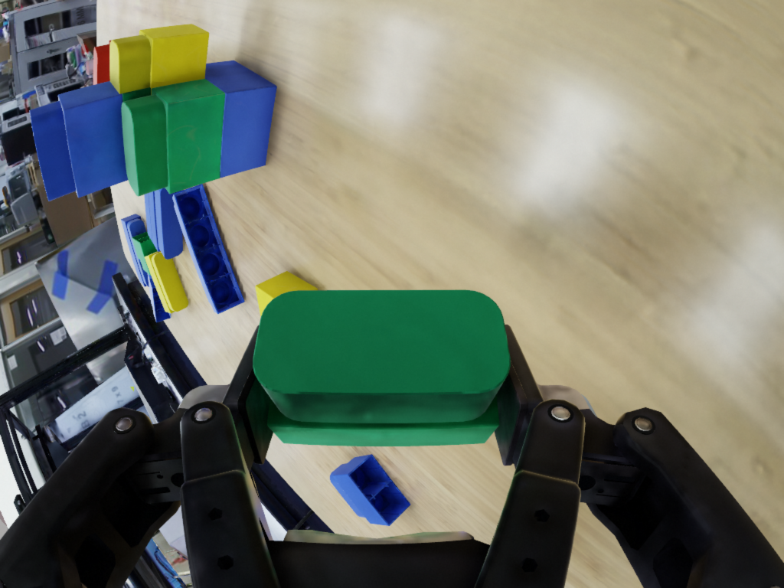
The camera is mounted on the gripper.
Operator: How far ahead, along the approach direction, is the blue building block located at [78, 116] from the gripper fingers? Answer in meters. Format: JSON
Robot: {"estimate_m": 0.086}
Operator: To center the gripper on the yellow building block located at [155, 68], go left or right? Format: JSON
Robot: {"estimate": "left"}
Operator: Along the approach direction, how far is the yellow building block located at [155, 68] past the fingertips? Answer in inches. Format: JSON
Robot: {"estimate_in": 4.6}
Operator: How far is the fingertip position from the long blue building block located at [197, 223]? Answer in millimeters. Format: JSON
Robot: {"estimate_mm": 324}
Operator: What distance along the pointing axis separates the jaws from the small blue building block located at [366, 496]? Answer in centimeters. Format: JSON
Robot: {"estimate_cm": 10.8}
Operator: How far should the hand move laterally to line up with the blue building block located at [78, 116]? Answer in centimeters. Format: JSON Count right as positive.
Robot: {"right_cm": -17.7}
